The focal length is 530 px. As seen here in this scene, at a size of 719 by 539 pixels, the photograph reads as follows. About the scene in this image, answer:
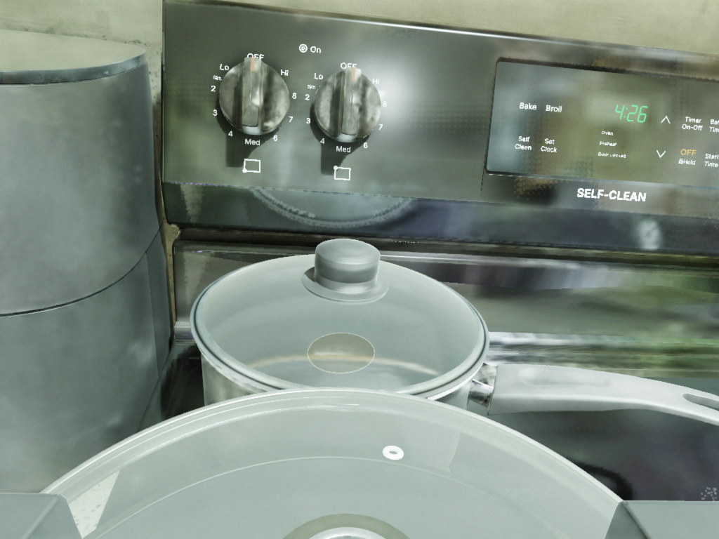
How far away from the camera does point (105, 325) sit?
13.94 inches

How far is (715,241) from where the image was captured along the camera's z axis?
494 mm

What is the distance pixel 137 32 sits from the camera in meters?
0.50

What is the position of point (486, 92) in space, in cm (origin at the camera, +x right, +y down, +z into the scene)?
(10.5, -14.5, 43.4)

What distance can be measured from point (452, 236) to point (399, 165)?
8.2cm

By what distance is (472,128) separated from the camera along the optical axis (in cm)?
43.7

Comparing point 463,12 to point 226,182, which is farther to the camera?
point 463,12

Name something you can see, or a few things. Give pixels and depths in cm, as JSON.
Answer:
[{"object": "glass lid", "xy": [376, 314], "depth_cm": 31.7}]

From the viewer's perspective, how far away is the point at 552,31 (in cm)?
53.6

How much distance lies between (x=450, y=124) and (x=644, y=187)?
0.18 m

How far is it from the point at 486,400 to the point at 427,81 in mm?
254

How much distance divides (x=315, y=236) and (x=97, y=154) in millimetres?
213

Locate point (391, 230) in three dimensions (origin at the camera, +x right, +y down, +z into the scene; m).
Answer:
(0.028, -0.034, 0.461)

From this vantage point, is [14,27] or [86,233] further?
[14,27]

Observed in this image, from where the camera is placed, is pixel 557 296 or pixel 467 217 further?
pixel 557 296

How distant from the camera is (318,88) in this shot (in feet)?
1.34

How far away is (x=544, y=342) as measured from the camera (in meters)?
0.52

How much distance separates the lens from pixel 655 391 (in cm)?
30.3
